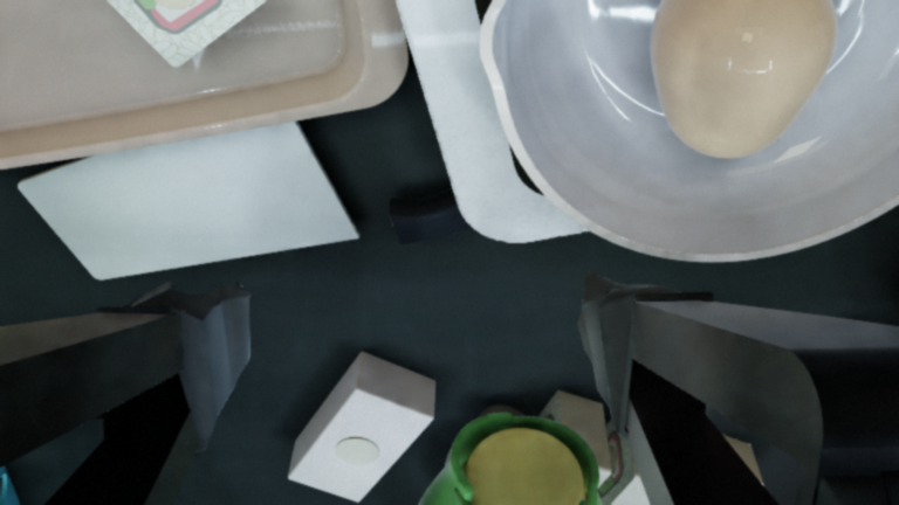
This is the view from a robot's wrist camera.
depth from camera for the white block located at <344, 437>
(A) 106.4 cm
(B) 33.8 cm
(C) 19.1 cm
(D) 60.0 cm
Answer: B
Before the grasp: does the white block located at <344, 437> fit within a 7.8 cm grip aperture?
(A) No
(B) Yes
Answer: B
